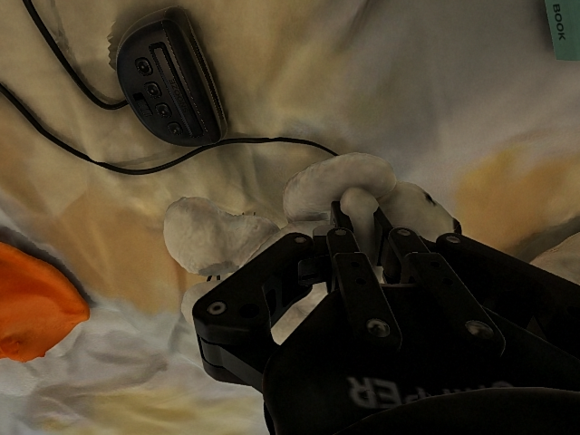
Need depth of the black electronic gadget seen at x=159, y=110 from the camera. (Unit: millimetres) Leave out the unit.

220

Which is the closer of the two, pixel x=327, y=71 or pixel x=529, y=163?

pixel x=327, y=71

Which of these two is further from the camera: pixel x=372, y=7, pixel x=355, y=179?

pixel x=372, y=7

in the picture how much farther away pixel x=265, y=149 is than pixel x=200, y=119
(Unit: millimetres) Leave out the unit.

47

I'd like to know the distance between pixel x=355, y=179 and the black electronic gadget seen at x=159, y=110. (Unit: millimetres) Leave out the unit.

166

Based on this photo, what's the distance between pixel x=327, y=71 and pixel x=529, y=163 (millimetres)? Leave out the unit.

259

Find the distance between pixel x=265, y=149 and pixel x=372, y=7. (Unit: millimetres) Leave out the unit.

138

Determine whether pixel x=470, y=287 is positioned at a distance of less than 70 millimeters from the camera.

No

